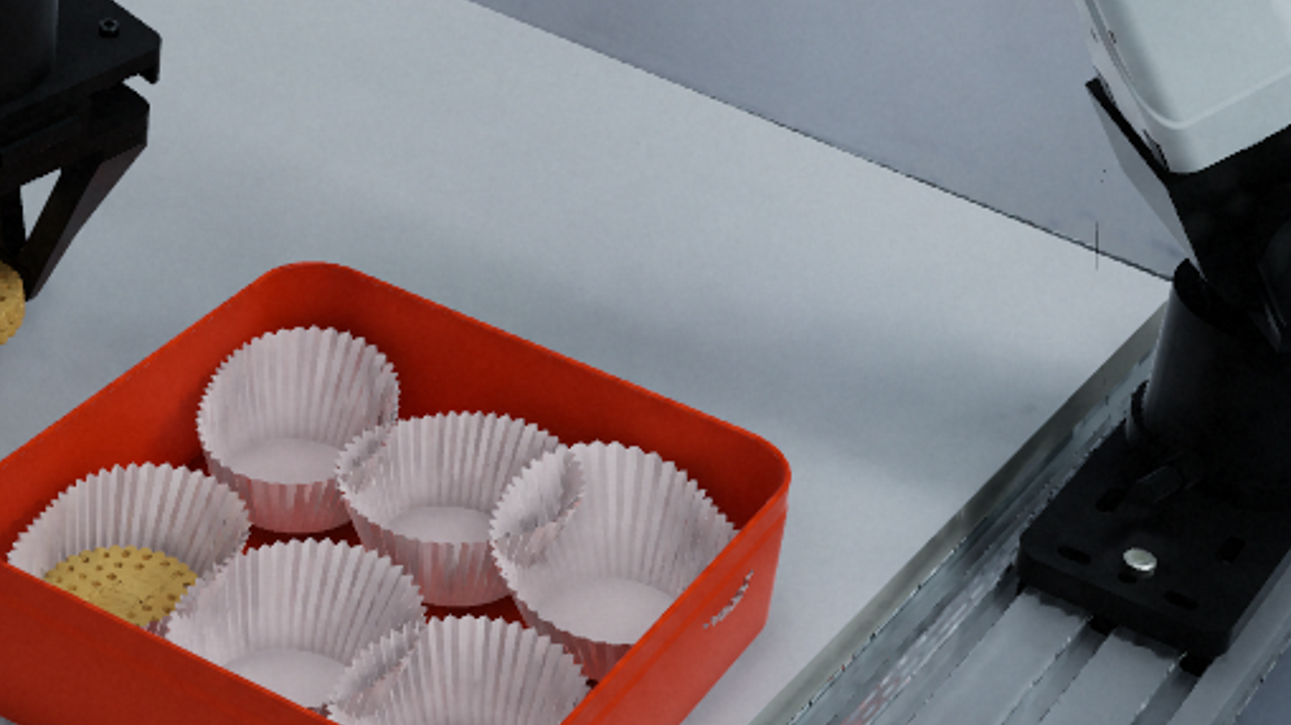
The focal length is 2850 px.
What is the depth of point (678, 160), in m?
1.115
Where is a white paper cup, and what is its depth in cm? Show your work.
Location: (186, 505)
Opposite edges: (53, 505), (235, 557)
Size in the image = √((235 − 53)² + (557 − 505)²) = 189 px
Physical size ≈ 5.5 cm
Distance = focal length × physical size ÷ size in the image = 2850 × 5.5 ÷ 189 = 82.9 cm
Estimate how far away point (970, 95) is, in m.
1.151
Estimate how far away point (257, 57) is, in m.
1.153
